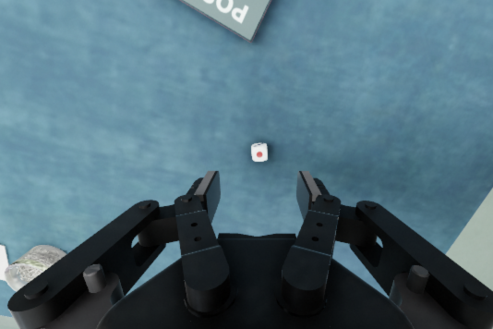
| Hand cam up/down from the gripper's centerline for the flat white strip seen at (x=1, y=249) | down |
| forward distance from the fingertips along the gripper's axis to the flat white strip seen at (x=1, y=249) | 112 mm |
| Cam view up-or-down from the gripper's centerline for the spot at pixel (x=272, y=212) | down |
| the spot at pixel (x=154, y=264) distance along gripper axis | 112 mm |
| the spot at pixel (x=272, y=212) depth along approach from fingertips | 110 mm |
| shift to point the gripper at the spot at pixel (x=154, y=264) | left 148 mm, down 178 mm |
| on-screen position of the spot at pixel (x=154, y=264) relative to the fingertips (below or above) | below |
